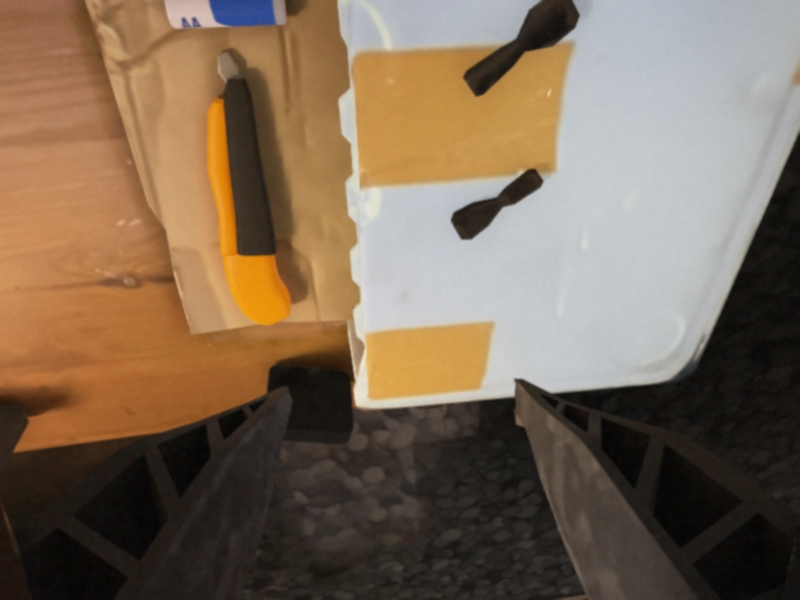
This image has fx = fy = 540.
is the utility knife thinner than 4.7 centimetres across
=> Yep
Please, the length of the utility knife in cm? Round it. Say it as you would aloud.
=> Thirteen centimetres
